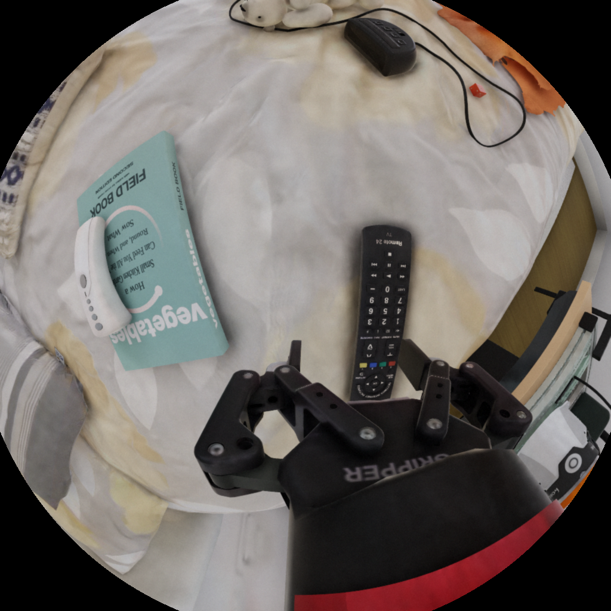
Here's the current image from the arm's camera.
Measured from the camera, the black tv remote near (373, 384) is 8.9 in away.
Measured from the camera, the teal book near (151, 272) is 7.4 in away.
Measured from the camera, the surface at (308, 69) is 5.9 in away.
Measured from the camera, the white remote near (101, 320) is 6.7 in away.
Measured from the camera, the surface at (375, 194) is 7.7 in away.
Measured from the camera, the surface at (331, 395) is 3.4 in away.
